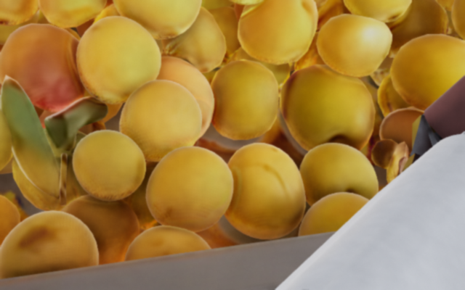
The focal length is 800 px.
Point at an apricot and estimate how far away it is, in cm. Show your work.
Location: (274, 186)
Opposite edges: (262, 239), (269, 144)
Span in pixels = sqrt((269 - 262)^2 + (239 - 144)^2) = 95 px
Actual span: about 4.1 cm
Distance from the camera = focal length * actual span / span in pixels = 800 * 4.1 / 95 = 34.5 cm
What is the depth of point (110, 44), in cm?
33.0
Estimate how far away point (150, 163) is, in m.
0.349
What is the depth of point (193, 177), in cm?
31.3
